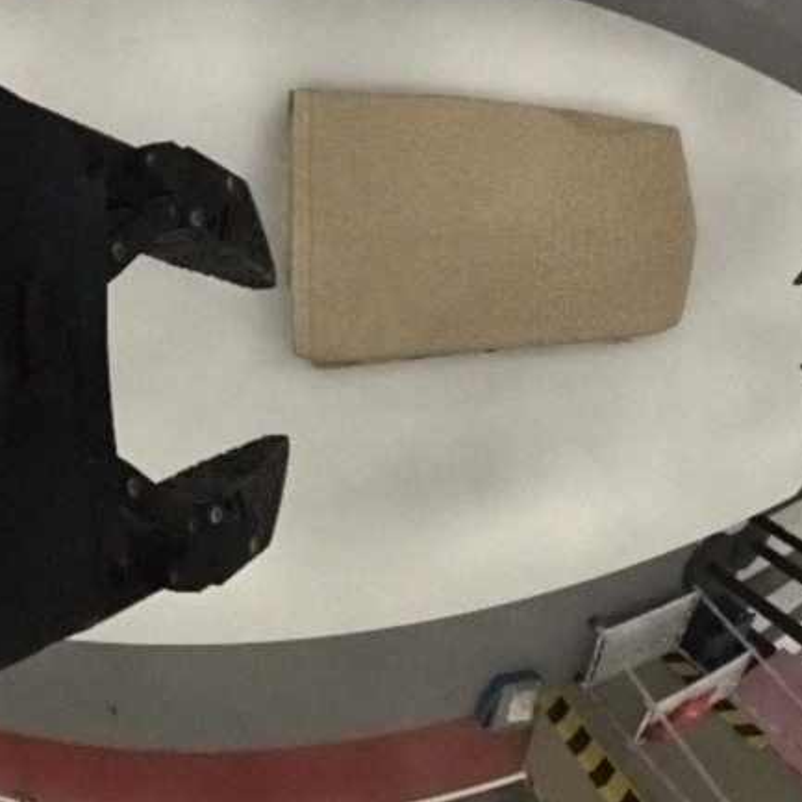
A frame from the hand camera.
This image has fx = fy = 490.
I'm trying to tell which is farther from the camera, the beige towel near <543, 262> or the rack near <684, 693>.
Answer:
rack
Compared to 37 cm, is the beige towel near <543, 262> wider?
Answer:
no
